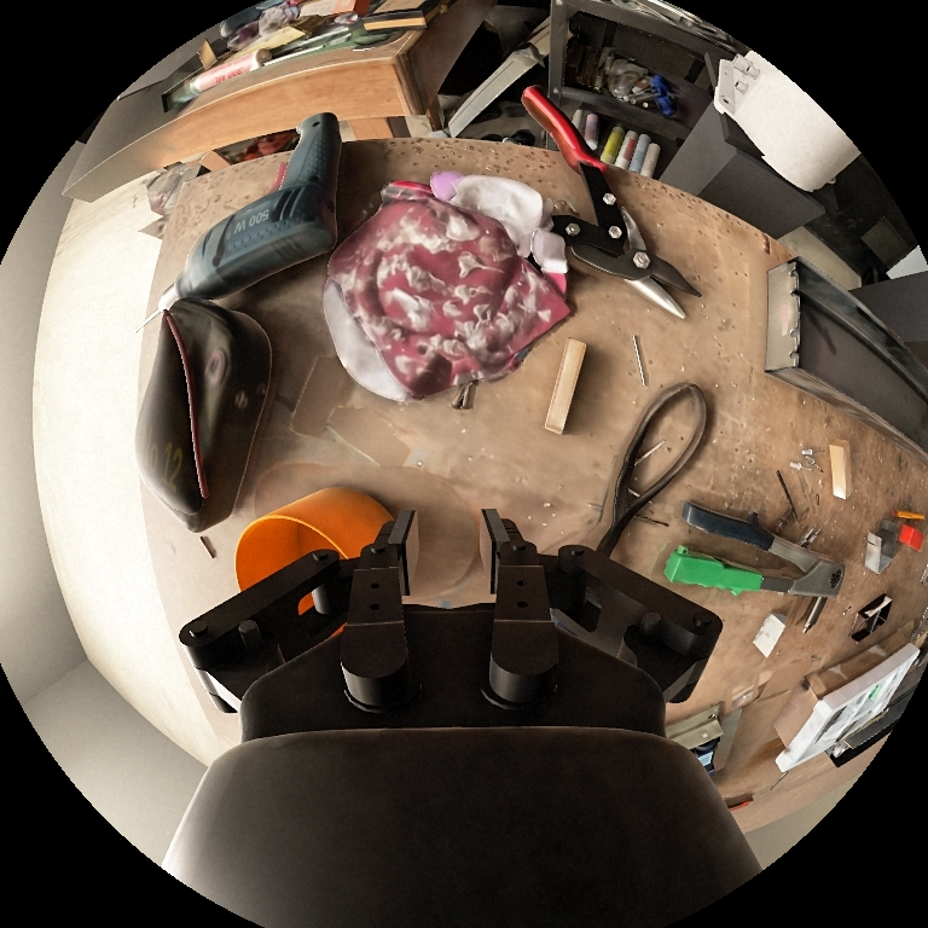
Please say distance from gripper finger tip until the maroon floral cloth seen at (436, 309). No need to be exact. 0.16 meters.
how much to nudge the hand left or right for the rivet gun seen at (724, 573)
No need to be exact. Something like 0.23 meters to the right.
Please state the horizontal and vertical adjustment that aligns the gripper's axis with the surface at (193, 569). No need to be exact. Roughly 0.32 meters to the left and 0.14 meters down.
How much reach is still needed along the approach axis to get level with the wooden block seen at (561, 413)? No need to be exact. 0.09 meters more.
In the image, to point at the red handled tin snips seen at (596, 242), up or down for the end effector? It has to go up to point at the red handled tin snips seen at (596, 242).
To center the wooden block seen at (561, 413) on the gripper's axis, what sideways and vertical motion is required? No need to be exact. The in-plane displacement from the gripper axis to the wooden block seen at (561, 413) amounts to 0.08 meters to the right and 0.05 meters up.
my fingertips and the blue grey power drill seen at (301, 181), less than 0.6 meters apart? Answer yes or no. Yes.
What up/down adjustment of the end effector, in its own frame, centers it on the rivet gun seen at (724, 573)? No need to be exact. In the tool frame, the vertical correction needed to align with the rivet gun seen at (724, 573) is 0.08 meters down.
